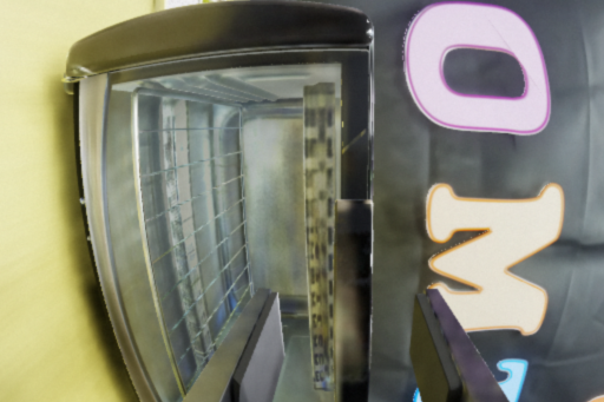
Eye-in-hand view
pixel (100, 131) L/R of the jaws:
Left.
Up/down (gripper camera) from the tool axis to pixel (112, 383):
Down.
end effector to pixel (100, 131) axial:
6.5 centimeters.
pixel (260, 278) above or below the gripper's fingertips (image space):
Above.
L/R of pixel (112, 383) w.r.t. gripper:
Left.
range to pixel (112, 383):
20.0 centimeters.
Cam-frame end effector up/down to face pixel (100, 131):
Up.
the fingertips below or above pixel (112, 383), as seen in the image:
Above.
